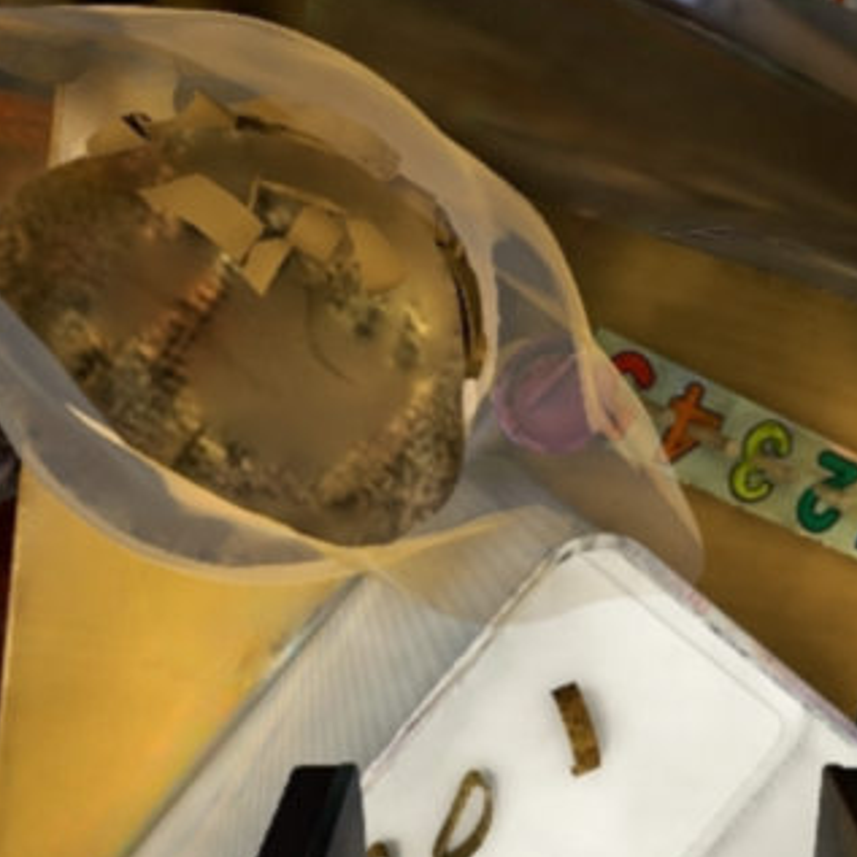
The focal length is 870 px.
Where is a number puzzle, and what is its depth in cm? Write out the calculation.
Location: (688, 423)
Endpoints: (716, 495), (761, 405)
Size in pixels = √((761 - 716)² + (495 - 405)²) = 101 px
Actual size ≈ 4.9 cm
Distance = focal length · actual size / size in pixels = 870 · 4.9 / 101 = 42.2 cm
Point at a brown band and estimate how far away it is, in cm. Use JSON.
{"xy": [479, 836], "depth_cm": 44.0}
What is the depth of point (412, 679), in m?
0.28
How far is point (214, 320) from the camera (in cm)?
23.7
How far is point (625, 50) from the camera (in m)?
0.14
